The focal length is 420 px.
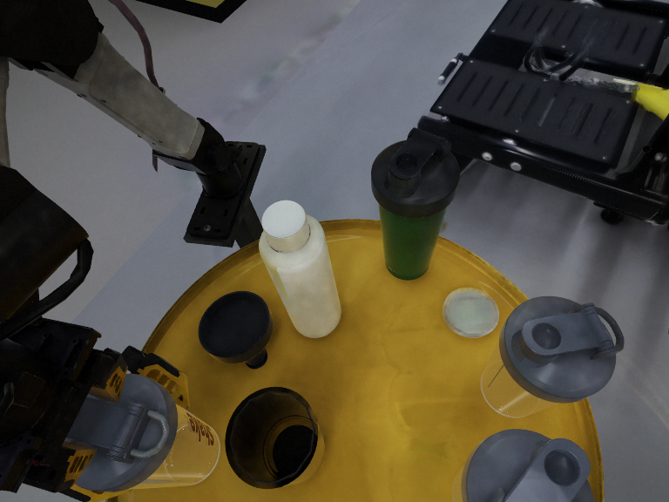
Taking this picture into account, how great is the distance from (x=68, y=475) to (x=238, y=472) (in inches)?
5.85

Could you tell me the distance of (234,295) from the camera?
57.1 centimetres

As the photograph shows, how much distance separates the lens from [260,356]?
563 mm

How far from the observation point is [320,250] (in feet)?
1.366

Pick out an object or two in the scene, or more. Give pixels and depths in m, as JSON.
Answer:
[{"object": "white bottle cap", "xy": [287, 230], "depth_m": 0.389}, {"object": "black shaker lid", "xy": [246, 338], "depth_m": 0.547}, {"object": "dark grey shaker lid", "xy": [420, 180], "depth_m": 0.431}, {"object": "white disc", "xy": [478, 311], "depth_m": 0.563}, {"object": "clear shaker", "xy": [564, 358], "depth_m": 0.352}]

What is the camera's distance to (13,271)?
8.08 inches

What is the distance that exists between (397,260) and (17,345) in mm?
412

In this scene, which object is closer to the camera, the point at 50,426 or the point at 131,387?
the point at 50,426

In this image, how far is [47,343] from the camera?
28.1 cm

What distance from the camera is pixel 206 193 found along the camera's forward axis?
690 mm

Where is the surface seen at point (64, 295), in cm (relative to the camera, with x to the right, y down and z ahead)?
(-15.0, 2.5, 23.5)

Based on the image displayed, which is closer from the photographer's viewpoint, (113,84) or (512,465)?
(512,465)

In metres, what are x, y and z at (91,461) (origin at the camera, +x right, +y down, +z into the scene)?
(-0.194, 0.168, 0.337)

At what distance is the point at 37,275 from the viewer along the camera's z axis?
0.217m

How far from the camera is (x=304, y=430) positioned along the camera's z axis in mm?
514

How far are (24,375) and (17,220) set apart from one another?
0.285ft

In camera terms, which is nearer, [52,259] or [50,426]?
[52,259]

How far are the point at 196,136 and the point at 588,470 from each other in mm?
538
